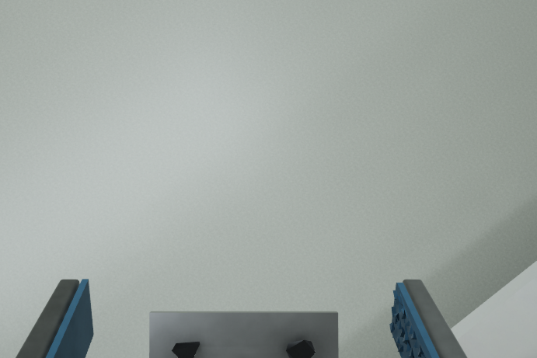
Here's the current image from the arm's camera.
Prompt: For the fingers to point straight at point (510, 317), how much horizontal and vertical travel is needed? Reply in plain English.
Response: 14.2 cm to the right and 7.5 cm down in the tool frame.

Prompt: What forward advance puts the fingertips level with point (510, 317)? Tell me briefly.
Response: Roughly 12.3 cm ahead of the tips.

